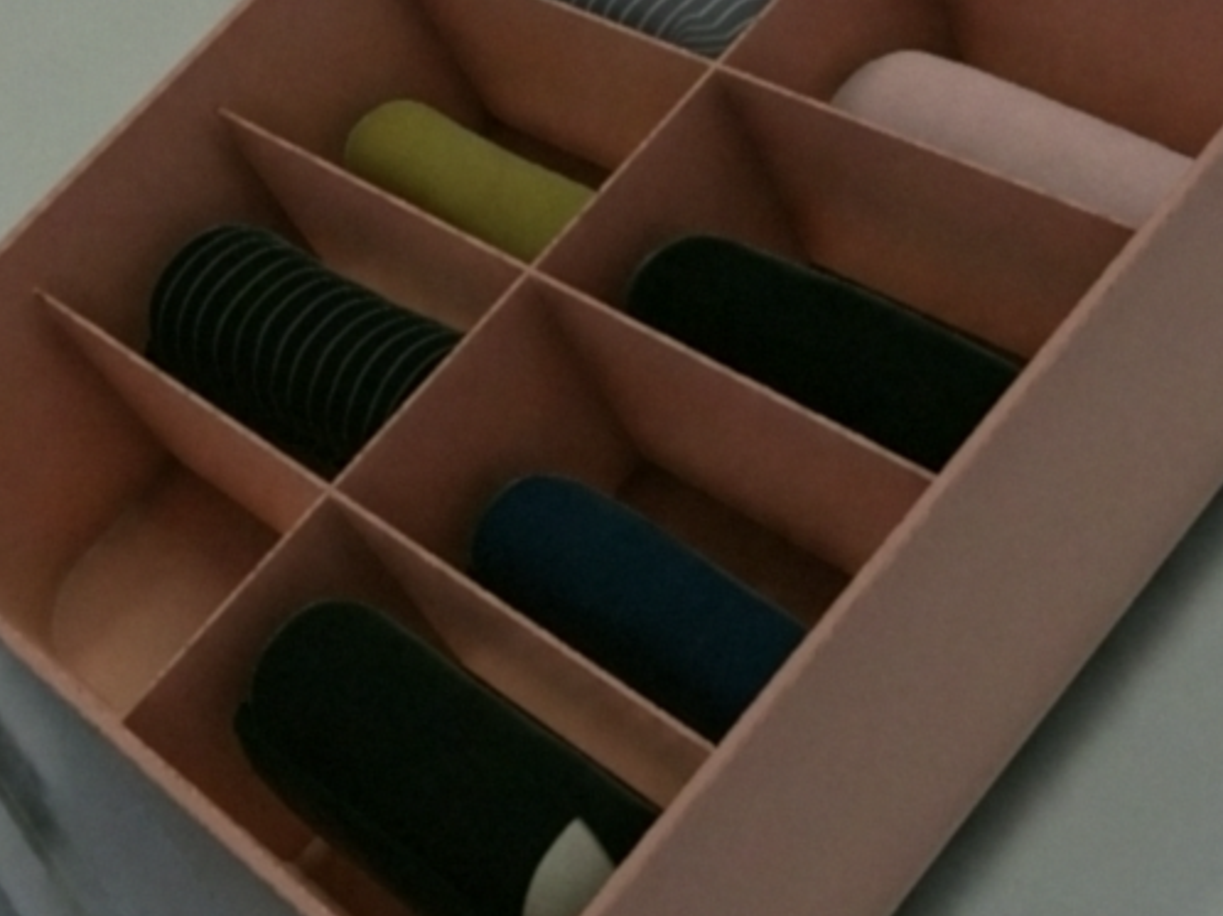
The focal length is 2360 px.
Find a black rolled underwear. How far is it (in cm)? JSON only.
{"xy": [543, 826], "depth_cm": 38.9}
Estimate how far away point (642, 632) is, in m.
0.439
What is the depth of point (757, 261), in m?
0.467
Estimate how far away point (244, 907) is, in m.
0.486
